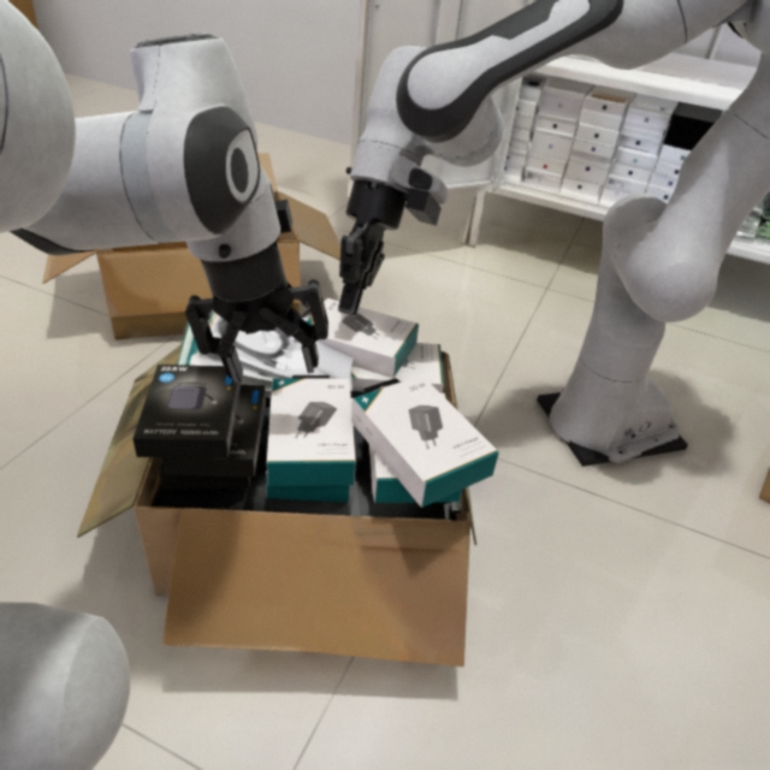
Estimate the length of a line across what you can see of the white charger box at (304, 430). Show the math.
Actual size ≈ 9.7 cm
Edges: (269, 430), (353, 430)
Size in pixels = 353 - 269 = 84 px
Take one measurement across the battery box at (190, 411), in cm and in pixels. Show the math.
Actual size ≈ 10.2 cm
Edges: (142, 410), (235, 413)
Size in pixels = sqrt((235 - 142)^2 + (413 - 410)^2) = 93 px
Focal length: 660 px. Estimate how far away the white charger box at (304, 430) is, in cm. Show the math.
Depth = focal length * actual size / size in pixels = 660 * 9.7 / 84 = 76.2 cm
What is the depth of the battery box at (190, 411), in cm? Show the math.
Depth = focal length * actual size / size in pixels = 660 * 10.2 / 93 = 72.4 cm
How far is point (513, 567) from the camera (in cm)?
91.5
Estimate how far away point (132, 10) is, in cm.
223.5
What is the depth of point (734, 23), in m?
0.797
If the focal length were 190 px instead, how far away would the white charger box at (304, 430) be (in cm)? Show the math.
Depth = focal length * actual size / size in pixels = 190 * 9.7 / 84 = 21.9 cm
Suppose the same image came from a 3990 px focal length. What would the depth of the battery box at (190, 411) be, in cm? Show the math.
Depth = focal length * actual size / size in pixels = 3990 * 10.2 / 93 = 437.6 cm
